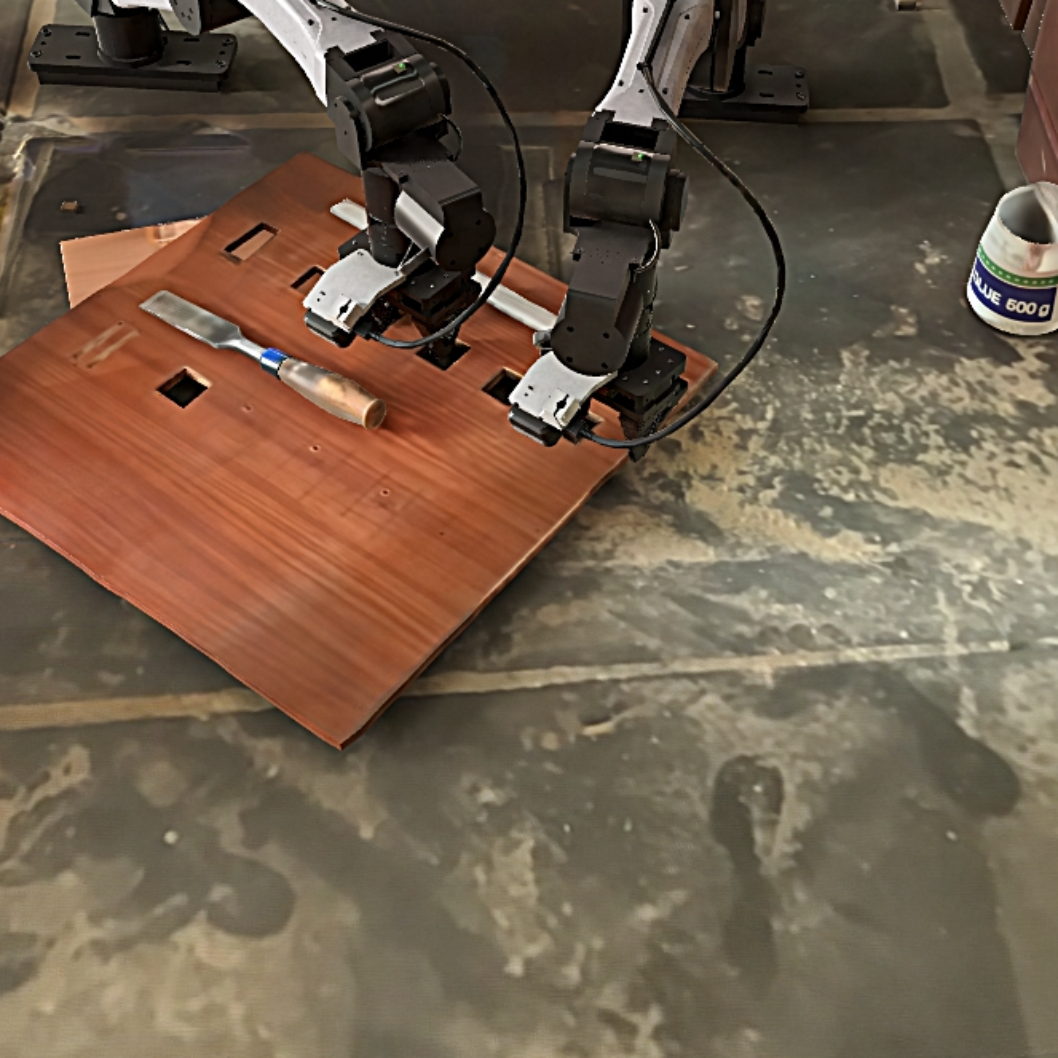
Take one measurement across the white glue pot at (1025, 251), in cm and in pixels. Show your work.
Actual size: about 14.4 cm
Edge pixels: (1010, 333), (1053, 183)
Apparent size = sqrt((1053 - 1010)^2 + (333 - 183)^2) = 156 px
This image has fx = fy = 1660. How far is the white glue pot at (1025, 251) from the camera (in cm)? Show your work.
Distance = focal length * actual size / apparent size = 1660 * 14.4 / 156 = 153.2 cm
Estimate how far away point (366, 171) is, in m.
1.32
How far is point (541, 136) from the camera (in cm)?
171.1
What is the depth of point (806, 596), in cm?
133.6
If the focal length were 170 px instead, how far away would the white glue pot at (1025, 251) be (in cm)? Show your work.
Distance = focal length * actual size / apparent size = 170 * 14.4 / 156 = 15.7 cm
